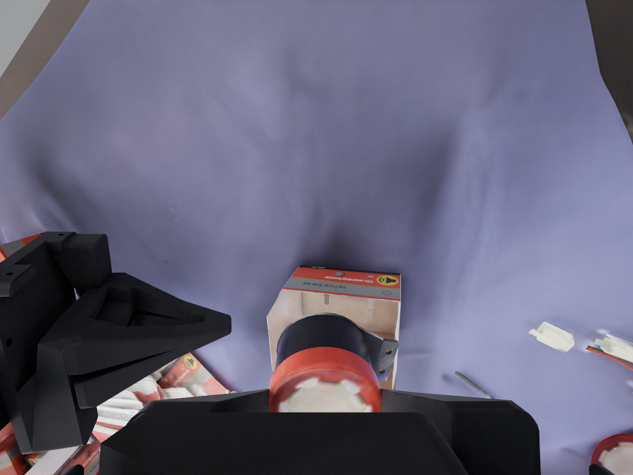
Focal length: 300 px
Which is the far one, the surface at (409, 437) or the surface at (153, 391)? Tell me briefly.
Answer: Looks like the surface at (153, 391).
Which is nearer to us in this shot, the surface at (53, 347) or the surface at (21, 23)? Tell me briefly.
Answer: The surface at (53, 347) is closest.
I'd like the distance from the camera to the surface at (340, 452). Tell me briefly.
Answer: The surface at (340, 452) sits about 2.3 in away.
Along the viewing direction, how far away is the surface at (343, 404)? Tell me briefly.
Answer: Its depth is about 5.2 in.
What is the distance between the camera and the surface at (56, 372)? Tell me briefly.
Answer: Around 5.6 in.
